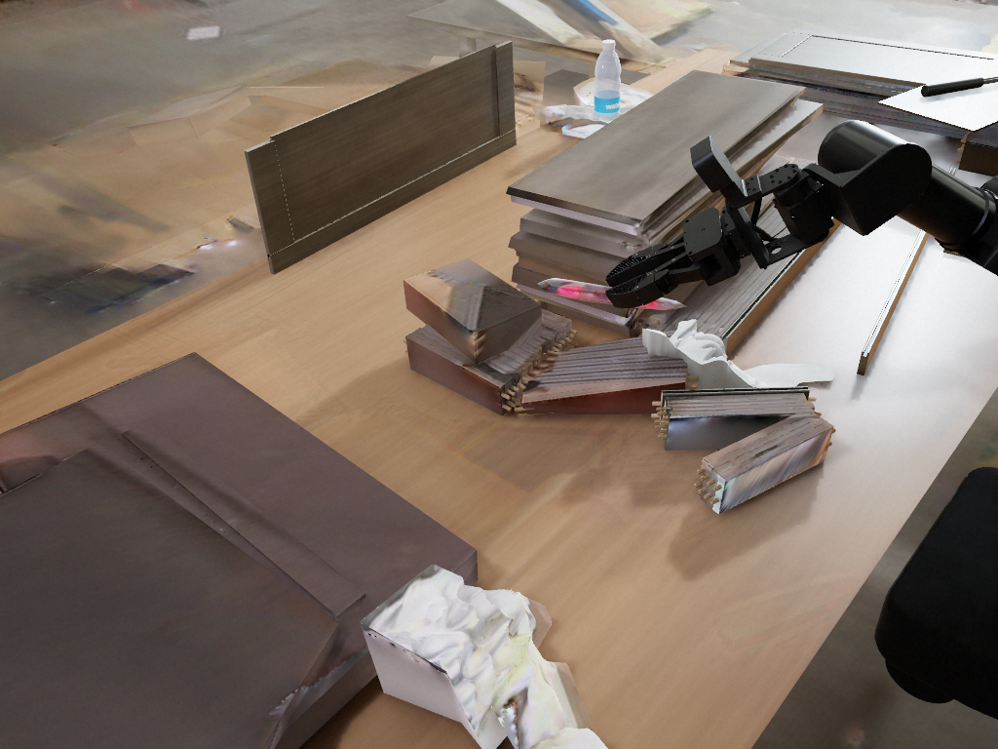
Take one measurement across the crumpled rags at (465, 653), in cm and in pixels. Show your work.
Actual span ≈ 19.2 cm
Edge pixels: (431, 564), (500, 742)
Span in pixels = √((500 − 431)² + (742 − 564)²) = 191 px
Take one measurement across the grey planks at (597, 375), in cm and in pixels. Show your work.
Actual span ≈ 23.5 cm
Edge pixels: (531, 377), (689, 374)
Span in pixels = √((689 − 531)² + (377 − 374)²) = 158 px
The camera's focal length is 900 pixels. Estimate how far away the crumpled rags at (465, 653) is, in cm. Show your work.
Depth = focal length × actual span / span in pixels = 900 × 19.2 / 191 = 90.5 cm
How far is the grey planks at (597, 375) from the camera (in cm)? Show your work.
Depth = focal length × actual span / span in pixels = 900 × 23.5 / 158 = 133.9 cm
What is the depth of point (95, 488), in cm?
117.0
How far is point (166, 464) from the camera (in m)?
1.218
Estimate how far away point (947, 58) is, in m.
2.170
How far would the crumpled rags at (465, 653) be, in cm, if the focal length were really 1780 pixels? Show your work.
Depth = focal length × actual span / span in pixels = 1780 × 19.2 / 191 = 178.9 cm
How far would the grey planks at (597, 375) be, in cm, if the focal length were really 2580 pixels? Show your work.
Depth = focal length × actual span / span in pixels = 2580 × 23.5 / 158 = 383.7 cm
